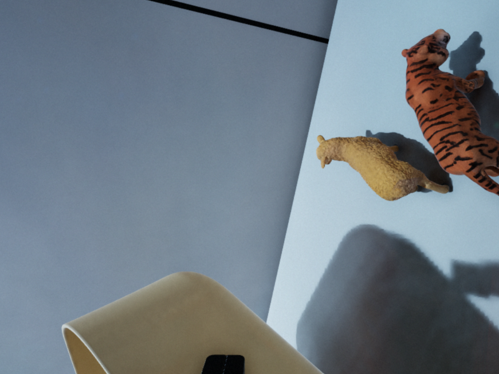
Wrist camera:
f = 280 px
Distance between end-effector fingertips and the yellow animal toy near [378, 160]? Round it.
15 centimeters
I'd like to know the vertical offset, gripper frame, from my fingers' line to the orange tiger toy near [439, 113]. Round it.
12 centimeters up
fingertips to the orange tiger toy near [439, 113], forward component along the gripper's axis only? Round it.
3 centimeters
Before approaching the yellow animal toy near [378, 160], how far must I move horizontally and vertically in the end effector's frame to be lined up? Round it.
9 centimeters right; 10 centimeters up
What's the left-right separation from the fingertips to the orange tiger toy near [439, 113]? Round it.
11 centimeters right
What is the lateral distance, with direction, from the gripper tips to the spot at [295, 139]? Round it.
6 centimeters right
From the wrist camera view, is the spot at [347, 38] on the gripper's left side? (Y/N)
N
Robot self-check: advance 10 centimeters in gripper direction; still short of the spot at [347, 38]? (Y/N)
Y
